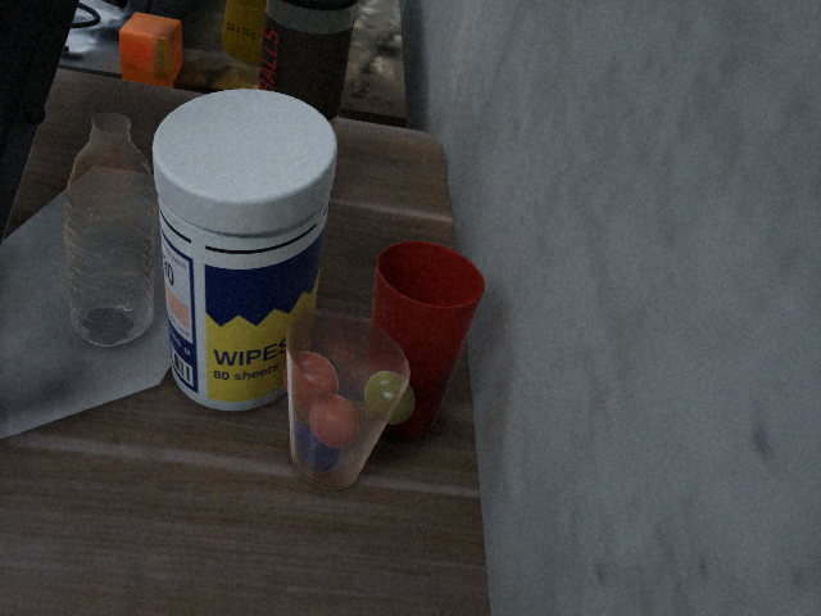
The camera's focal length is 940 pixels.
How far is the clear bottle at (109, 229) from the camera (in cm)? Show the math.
Actual size ~ 6.4 cm
Opposite edges: (64, 229), (157, 229)
Size in the image = 157 - 64 = 93 px
Distance from the camera = focal length * actual size / size in the image = 940 * 6.4 / 93 = 64.7 cm
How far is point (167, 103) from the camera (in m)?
1.00
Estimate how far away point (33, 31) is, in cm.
54.3
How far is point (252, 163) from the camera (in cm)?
56.4
